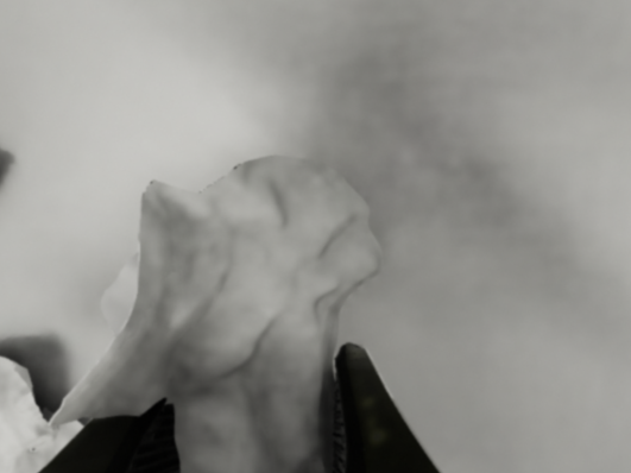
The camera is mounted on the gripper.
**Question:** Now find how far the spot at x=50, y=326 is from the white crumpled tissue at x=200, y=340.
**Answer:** Approx. 87 mm.

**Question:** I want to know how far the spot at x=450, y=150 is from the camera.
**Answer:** Approx. 135 mm.

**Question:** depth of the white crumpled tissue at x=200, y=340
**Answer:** Approx. 82 mm.

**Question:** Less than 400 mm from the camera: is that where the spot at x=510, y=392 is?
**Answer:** Yep.

